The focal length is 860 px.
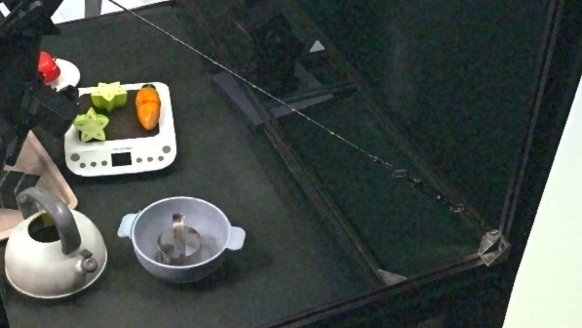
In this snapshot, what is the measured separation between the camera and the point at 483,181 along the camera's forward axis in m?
1.119

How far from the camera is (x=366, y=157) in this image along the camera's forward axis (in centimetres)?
125.1

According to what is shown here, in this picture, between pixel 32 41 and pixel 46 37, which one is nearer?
pixel 32 41

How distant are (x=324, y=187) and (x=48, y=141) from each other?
1.342ft

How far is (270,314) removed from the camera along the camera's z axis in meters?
1.031

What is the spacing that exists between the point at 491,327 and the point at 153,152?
0.531 m

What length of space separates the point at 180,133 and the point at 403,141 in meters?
0.326

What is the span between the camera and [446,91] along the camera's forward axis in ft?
3.690

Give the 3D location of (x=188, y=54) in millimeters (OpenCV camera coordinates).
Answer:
(-169, -181, 1422)

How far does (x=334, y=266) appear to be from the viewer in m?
1.093

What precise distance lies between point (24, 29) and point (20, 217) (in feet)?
0.844

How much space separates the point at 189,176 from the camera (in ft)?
3.949

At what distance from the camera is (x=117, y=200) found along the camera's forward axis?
1.161 metres

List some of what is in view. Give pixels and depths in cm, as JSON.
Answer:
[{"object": "dark green block", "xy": [10, 195], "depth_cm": 111.6}, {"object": "silver metal cylinder", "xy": [167, 239], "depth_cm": 108.4}]

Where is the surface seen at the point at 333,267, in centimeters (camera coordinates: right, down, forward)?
(5.4, 13.1, 109.1)

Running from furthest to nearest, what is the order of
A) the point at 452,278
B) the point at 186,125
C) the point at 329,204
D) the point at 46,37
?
the point at 46,37 → the point at 186,125 → the point at 329,204 → the point at 452,278

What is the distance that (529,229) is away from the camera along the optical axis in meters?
1.054

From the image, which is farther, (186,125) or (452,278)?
(186,125)
